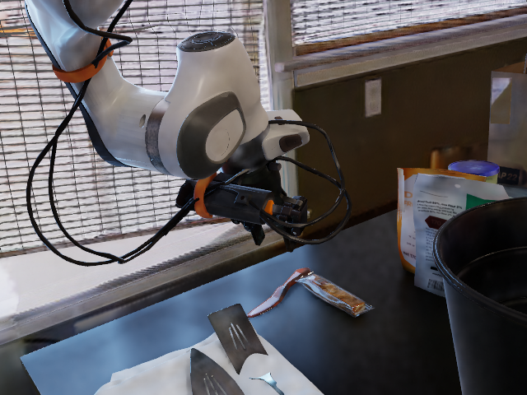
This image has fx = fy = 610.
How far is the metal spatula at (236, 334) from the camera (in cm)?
87.6
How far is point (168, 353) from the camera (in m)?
0.87
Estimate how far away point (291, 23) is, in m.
1.70
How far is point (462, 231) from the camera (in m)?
0.62
